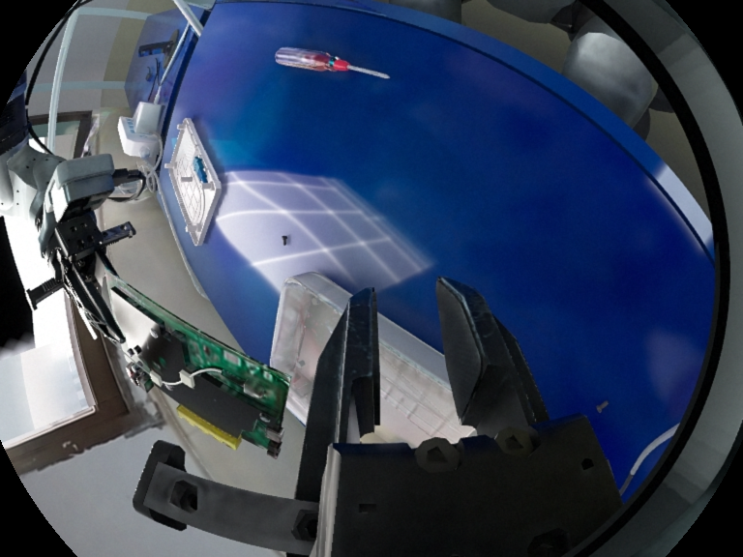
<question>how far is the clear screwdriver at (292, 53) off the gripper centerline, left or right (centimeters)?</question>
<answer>Maybe 7.7 centimeters to the left.</answer>
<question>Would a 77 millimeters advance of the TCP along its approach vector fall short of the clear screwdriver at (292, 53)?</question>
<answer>yep</answer>
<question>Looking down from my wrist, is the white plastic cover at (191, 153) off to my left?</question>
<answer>yep</answer>
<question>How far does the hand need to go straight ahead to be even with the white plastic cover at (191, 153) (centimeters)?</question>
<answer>Close to 24.4 centimeters.</answer>
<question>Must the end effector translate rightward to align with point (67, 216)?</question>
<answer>nope</answer>
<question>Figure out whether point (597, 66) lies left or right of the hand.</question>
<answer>For point (597, 66), it's right.</answer>
